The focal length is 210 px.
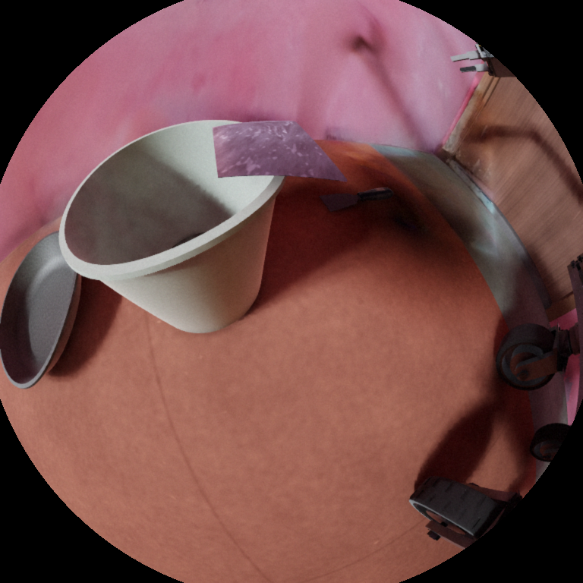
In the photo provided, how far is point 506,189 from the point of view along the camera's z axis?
0.484 m

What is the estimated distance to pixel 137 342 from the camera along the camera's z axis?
9.65 inches

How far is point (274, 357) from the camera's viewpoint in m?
0.267

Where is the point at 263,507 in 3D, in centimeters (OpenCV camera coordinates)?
(-3.6, 27.8, 17.3)

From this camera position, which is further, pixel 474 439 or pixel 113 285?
pixel 474 439

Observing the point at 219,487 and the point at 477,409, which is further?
the point at 477,409

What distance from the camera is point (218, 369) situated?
0.250 metres

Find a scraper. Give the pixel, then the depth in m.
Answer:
(331, 204), 0.401 m

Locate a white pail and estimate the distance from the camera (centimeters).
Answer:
[170, 183], 23.2 centimeters

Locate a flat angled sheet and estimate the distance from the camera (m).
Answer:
(303, 159), 0.141 m

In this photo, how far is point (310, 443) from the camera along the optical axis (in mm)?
222

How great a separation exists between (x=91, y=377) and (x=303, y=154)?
40.1cm

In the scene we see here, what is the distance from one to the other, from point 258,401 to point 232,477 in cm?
11.4

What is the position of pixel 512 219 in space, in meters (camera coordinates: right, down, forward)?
(0.919, -0.301, 0.507)

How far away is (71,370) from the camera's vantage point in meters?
0.199

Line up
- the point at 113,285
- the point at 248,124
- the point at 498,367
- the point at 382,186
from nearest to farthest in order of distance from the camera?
1. the point at 113,285
2. the point at 248,124
3. the point at 498,367
4. the point at 382,186

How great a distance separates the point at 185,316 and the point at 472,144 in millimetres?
1176

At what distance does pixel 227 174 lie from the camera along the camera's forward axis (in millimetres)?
110

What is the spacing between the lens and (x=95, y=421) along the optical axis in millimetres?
178

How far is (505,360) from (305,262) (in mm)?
477
